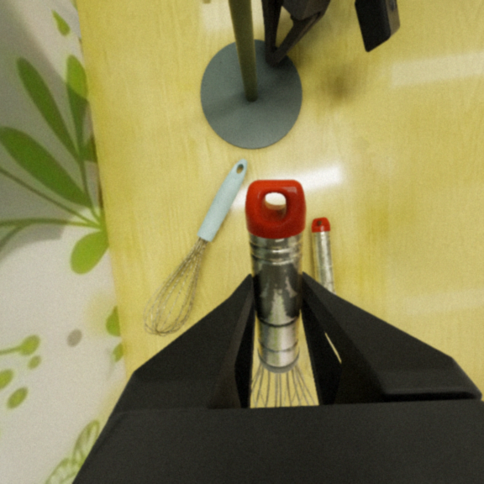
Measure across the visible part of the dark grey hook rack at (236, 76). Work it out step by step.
Physical size ≈ 13.4 cm
Edges: (209, 62), (302, 93)
Apparent size = √((302 − 209)² + (93 − 62)²) = 98 px
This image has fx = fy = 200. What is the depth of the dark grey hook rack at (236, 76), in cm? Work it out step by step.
Distance from the camera = focal length × physical size / apparent size = 200 × 13.4 / 98 = 27.3 cm
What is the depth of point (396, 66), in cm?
27.9
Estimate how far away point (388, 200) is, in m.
0.299
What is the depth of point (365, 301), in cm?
31.6
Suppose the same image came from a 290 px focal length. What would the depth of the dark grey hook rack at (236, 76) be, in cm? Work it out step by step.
Distance from the camera = focal length × physical size / apparent size = 290 × 13.4 / 98 = 39.7 cm
